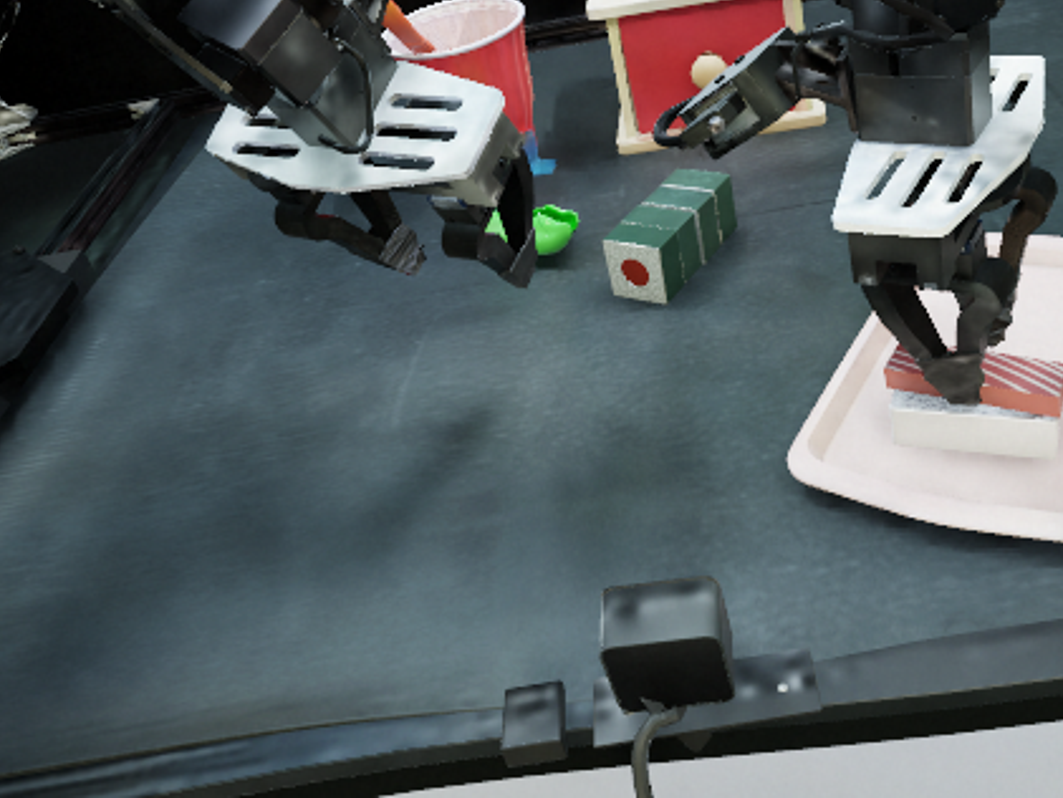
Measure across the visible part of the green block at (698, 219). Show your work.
Actual size ≈ 4.5 cm
Opposite edges: (665, 187), (719, 240)
Size in pixels = √((719 - 665)² + (240 - 187)²) = 76 px
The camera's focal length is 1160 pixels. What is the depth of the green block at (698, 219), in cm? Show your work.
Distance = focal length × actual size / size in pixels = 1160 × 4.5 / 76 = 68.7 cm
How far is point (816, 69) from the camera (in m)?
0.47
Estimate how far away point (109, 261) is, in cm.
83.9
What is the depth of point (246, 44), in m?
0.41
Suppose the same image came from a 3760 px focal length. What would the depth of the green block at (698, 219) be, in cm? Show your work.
Distance = focal length × actual size / size in pixels = 3760 × 4.5 / 76 = 222.6 cm
